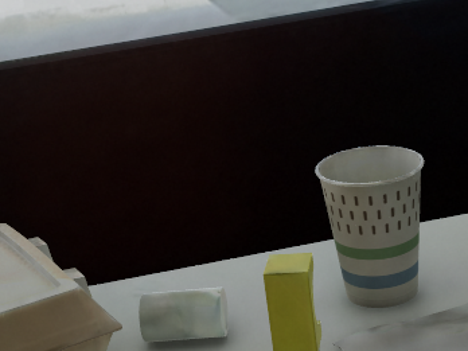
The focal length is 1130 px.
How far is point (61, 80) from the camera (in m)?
1.52
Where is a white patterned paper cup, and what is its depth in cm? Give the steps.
Location: (359, 207)
Edge pixels: (369, 146), (369, 307)
Size in the image = 307 − 146 = 161 px
True size ≈ 13.5 cm
Depth = focal length × true size / size in the image = 1130 × 13.5 / 161 = 94.8 cm
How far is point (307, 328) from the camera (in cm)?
73.2
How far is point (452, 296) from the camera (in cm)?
92.5
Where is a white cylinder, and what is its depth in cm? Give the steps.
Location: (170, 308)
Edge pixels: (138, 318), (228, 311)
Size in the image = √((228 − 138)² + (318 − 311)²) = 90 px
True size ≈ 7.2 cm
Depth = focal length × true size / size in the image = 1130 × 7.2 / 90 = 90.4 cm
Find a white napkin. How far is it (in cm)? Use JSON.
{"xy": [464, 344], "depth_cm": 84.3}
